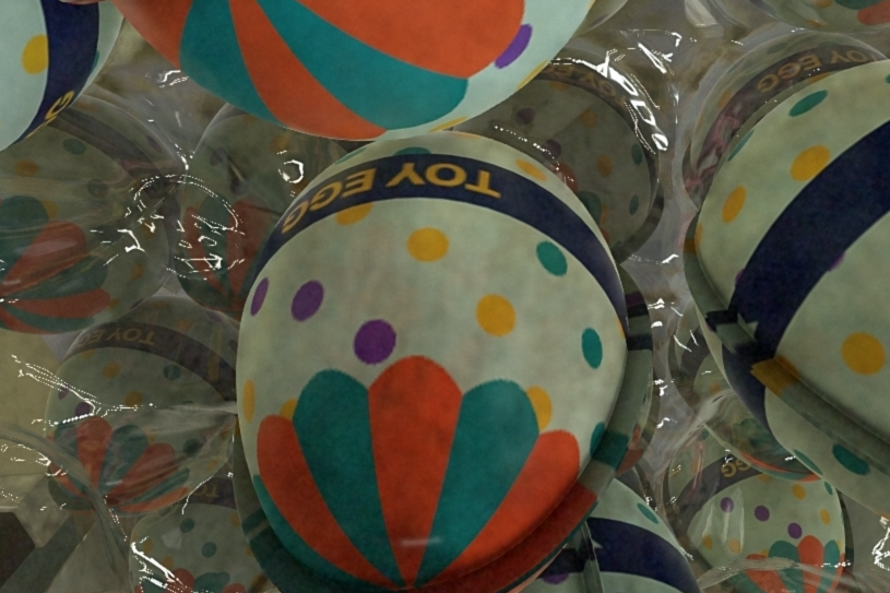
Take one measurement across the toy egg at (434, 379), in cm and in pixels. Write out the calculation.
Actual size: about 4.2 cm
Edges: (236, 371), (647, 389)
Size in pixels = sqrt((647 - 236)^2 + (389 - 371)^2) = 411 px
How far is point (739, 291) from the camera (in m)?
0.076
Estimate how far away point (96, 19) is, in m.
0.073
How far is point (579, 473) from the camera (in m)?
0.064
